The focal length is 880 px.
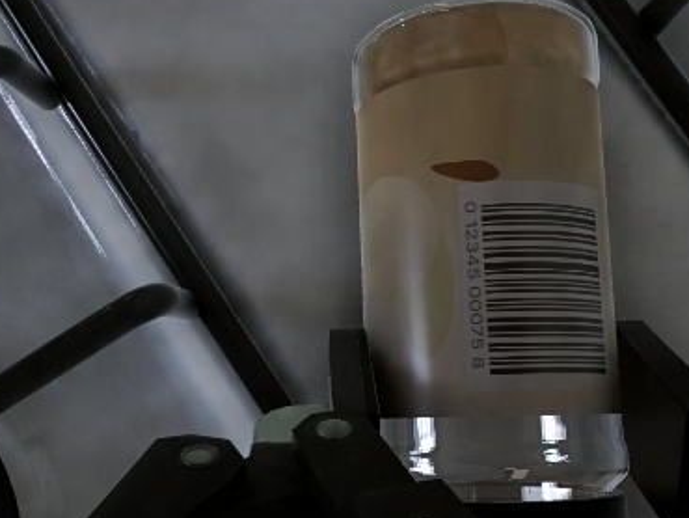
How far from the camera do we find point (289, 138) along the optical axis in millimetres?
192

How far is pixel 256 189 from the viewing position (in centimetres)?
18.9

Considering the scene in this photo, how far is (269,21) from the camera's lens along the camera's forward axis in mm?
196

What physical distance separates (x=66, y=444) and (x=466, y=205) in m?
0.12

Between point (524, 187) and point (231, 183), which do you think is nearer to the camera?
point (524, 187)

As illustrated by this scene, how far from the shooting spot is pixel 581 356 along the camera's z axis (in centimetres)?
14.3

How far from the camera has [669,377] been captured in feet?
0.46

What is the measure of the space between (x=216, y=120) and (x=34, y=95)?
0.04 m

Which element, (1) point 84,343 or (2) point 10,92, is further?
(2) point 10,92

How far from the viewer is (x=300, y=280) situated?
186 mm

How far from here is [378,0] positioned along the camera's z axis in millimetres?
198

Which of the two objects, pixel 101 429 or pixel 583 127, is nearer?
pixel 583 127

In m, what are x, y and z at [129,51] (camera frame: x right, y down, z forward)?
(-0.048, -0.046, 0.194)

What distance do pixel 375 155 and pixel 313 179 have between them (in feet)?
0.12

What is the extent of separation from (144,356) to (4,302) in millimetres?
37

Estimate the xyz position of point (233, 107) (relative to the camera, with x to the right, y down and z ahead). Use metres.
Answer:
(-0.025, -0.033, 0.192)

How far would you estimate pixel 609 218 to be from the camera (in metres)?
0.19

